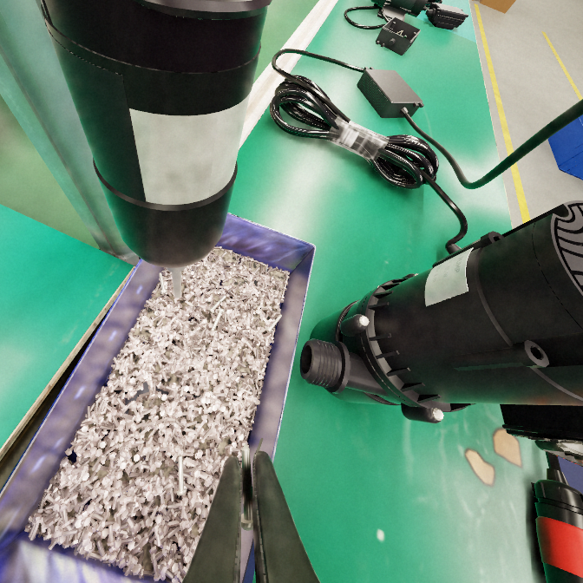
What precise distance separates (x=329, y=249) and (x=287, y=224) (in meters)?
0.054

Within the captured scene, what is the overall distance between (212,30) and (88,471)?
22.9 centimetres

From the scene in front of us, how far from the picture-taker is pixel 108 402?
17.0cm

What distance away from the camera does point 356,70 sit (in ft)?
1.478

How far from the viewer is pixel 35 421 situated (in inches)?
6.32

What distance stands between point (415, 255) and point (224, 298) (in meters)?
0.238

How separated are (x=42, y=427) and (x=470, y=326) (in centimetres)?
19.9

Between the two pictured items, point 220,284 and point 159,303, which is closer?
point 159,303

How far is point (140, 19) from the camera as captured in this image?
2.2 cm

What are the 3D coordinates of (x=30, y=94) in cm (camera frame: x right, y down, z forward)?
(-9.4, -7.2, 6.6)

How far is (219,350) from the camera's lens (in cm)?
20.8

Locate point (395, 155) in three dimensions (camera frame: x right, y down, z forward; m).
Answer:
(0.121, -0.175, 0.323)

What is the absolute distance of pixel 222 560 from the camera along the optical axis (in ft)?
0.176

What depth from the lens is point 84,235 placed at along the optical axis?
0.206m

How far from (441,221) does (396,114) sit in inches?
8.45

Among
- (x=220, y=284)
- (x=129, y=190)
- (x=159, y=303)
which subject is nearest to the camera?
(x=129, y=190)

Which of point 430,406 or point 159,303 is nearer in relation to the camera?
point 430,406

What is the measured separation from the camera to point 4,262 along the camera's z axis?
148mm

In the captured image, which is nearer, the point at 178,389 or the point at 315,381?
the point at 315,381

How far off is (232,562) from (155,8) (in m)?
0.085

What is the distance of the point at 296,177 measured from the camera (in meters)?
0.316

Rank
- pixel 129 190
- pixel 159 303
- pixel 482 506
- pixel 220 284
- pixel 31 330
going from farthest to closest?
pixel 482 506
pixel 220 284
pixel 159 303
pixel 31 330
pixel 129 190

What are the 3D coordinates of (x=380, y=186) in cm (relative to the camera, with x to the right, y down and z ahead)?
(11.4, -15.3, 36.2)
